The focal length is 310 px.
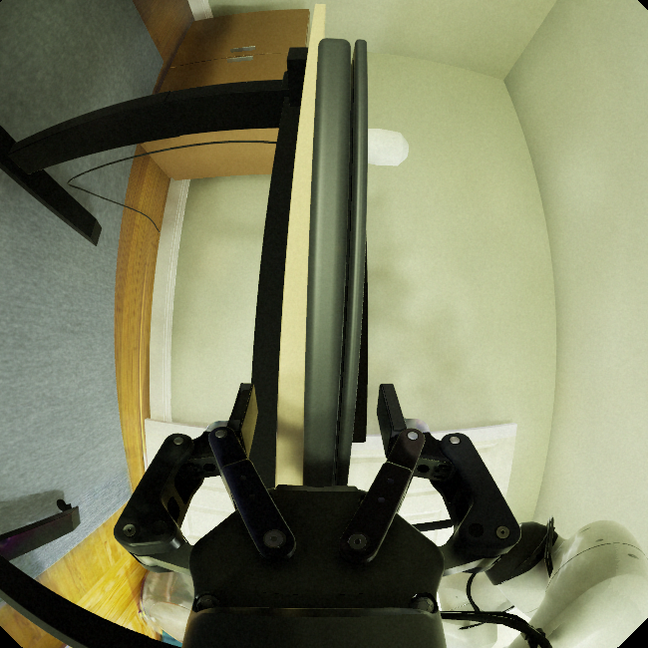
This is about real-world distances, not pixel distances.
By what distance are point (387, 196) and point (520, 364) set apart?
1254 mm

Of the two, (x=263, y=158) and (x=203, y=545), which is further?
(x=263, y=158)

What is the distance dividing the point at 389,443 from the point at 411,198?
5.648 ft

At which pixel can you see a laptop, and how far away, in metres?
[347, 96], 0.102 metres

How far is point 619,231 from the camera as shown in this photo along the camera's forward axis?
39.36 inches

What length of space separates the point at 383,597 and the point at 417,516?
1686mm

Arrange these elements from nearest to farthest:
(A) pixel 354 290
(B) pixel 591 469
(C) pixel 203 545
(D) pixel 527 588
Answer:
(C) pixel 203 545, (A) pixel 354 290, (D) pixel 527 588, (B) pixel 591 469

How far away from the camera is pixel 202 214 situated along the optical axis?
1.575m

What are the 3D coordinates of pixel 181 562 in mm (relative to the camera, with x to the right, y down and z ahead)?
(-47, 80, 73)

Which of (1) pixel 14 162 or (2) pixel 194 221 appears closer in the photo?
(1) pixel 14 162

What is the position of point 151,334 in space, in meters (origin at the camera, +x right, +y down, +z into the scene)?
(-0.952, 0.064, 1.515)

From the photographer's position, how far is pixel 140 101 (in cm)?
41.3

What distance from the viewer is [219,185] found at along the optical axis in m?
1.588

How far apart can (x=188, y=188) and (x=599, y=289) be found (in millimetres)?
2413

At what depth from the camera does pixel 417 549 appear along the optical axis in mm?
77

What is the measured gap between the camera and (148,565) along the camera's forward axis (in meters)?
0.076

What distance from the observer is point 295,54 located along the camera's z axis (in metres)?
0.335

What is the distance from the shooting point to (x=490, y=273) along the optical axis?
1.590 meters
